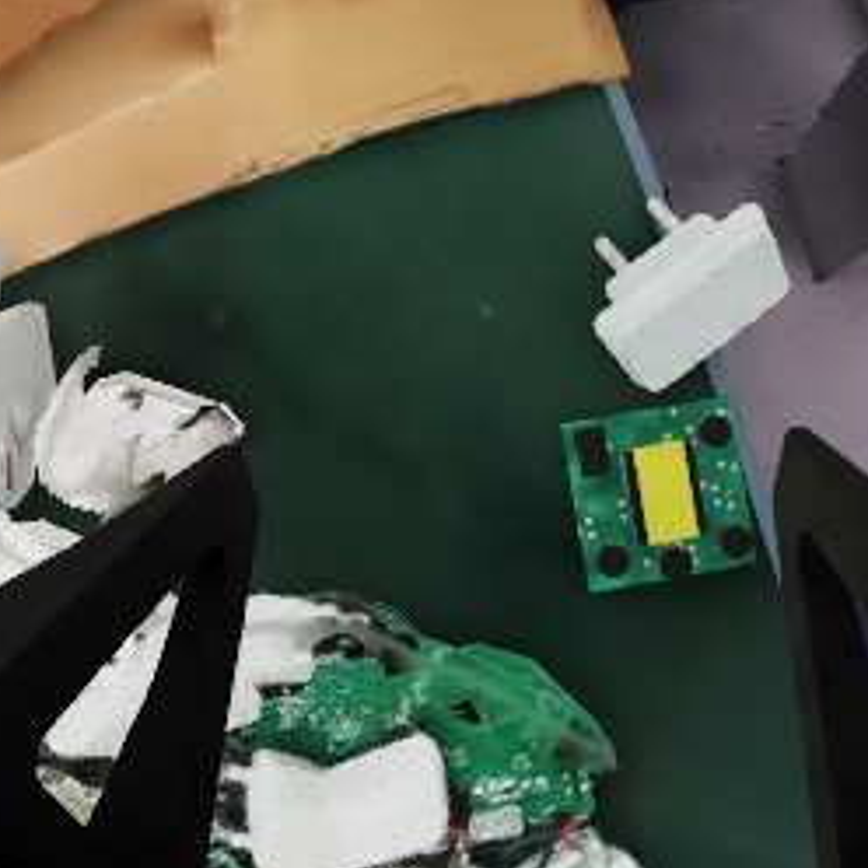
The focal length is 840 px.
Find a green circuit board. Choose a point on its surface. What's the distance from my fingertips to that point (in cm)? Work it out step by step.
Where the fingertips would meet: pixel (508, 470), depth ≈ 11.8 cm
Green circuit board: pixel (659, 488), depth ≈ 20.9 cm
Forward = object depth − fingertip depth = 20.9 − 11.8 = 9.1 cm
Right of the fingertips ≈ 3.2 cm
Down from the fingertips ≈ 1.4 cm
Distance = √(forward² + right² + down²) = √(9.1² + 3.2² + 1.4²) = 9.7 cm
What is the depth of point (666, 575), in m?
0.21
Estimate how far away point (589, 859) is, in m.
0.20
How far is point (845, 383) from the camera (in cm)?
72.4
